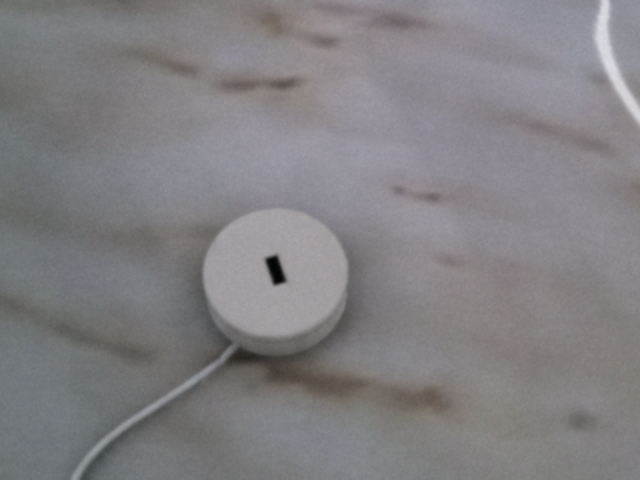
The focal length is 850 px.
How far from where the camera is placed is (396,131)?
412 millimetres

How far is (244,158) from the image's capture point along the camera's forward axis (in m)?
0.401

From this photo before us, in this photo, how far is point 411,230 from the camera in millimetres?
385

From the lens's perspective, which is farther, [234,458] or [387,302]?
[387,302]

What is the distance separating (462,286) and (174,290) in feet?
0.411

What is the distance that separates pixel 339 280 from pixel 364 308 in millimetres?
27

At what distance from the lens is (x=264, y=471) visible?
0.329m

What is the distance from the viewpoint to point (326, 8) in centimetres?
44.9

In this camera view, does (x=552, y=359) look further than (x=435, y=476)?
Yes

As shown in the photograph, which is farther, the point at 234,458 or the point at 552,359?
the point at 552,359

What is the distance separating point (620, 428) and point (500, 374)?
0.171ft

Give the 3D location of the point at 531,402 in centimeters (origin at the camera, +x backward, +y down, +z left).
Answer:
(-34.6, 6.7, -8.7)

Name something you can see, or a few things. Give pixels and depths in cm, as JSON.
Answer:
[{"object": "white round docking station", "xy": [279, 299], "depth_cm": 34.0}]

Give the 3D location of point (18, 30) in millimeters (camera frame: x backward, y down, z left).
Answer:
(-434, -107, 153)

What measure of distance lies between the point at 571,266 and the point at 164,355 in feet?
0.598

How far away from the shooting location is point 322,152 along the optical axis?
0.404 m

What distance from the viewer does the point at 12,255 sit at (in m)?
0.372

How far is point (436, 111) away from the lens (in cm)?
41.8
